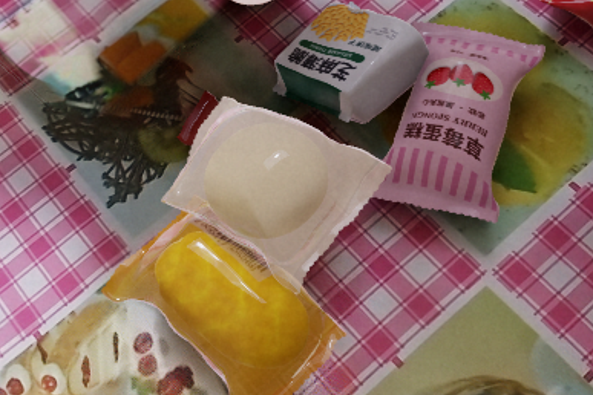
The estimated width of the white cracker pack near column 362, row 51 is 3 in.
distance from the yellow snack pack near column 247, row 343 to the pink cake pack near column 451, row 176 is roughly 5 in
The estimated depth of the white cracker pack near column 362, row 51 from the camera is 18 in.
